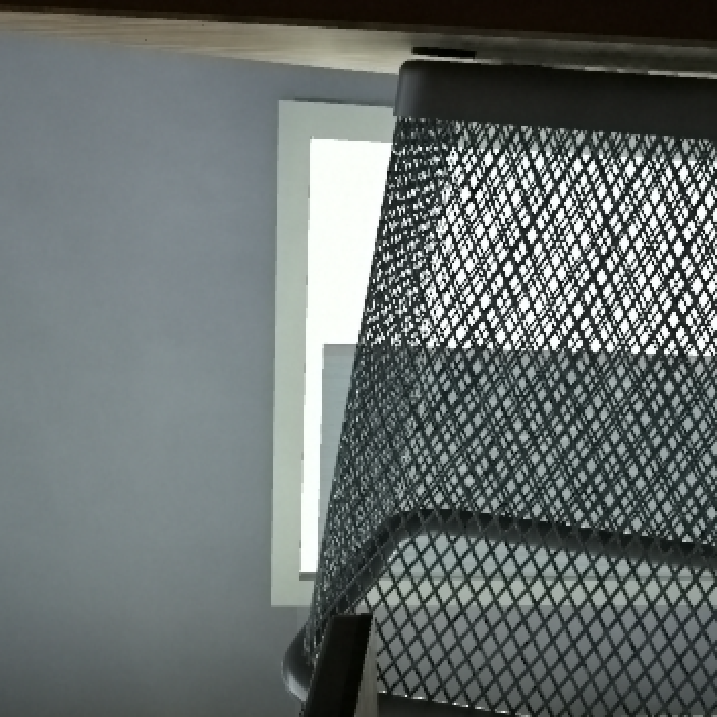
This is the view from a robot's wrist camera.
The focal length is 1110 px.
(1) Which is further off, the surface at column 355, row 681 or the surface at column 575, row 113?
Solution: the surface at column 575, row 113
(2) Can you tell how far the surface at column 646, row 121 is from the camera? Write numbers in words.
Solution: one hundred sixty-seven millimetres
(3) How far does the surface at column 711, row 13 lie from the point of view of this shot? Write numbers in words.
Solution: one hundred forty-five millimetres
